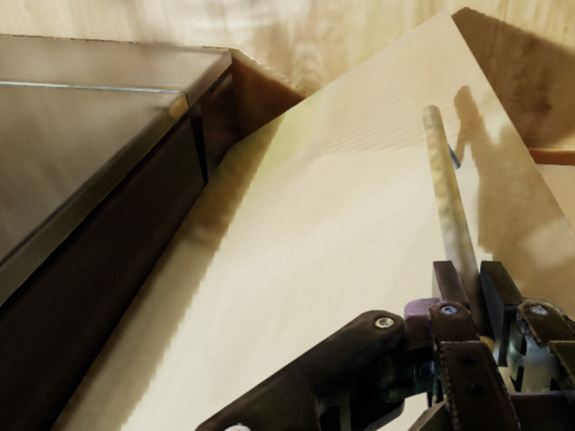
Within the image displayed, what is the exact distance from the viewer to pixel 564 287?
0.154m

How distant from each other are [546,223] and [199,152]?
2.231 feet

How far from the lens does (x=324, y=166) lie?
0.432m

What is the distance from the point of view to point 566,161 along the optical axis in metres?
0.773

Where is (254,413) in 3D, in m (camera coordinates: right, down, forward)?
(-0.005, 0.038, 0.088)

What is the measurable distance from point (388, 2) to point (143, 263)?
1.719 feet

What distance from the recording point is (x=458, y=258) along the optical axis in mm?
160

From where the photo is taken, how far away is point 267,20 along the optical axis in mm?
761

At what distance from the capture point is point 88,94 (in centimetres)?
62.1

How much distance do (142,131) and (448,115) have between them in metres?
0.329

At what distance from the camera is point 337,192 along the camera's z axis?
366 mm

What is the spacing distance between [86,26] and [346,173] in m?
0.635

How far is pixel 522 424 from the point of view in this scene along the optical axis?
7.7 centimetres

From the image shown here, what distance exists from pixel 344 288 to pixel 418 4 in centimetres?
60.1

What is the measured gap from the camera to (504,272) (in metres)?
0.142

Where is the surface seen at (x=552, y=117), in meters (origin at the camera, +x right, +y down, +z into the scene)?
(0.485, -0.182, 0.735)

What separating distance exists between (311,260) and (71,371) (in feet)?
0.825

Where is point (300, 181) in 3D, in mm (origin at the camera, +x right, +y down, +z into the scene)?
(18, -32, 442)
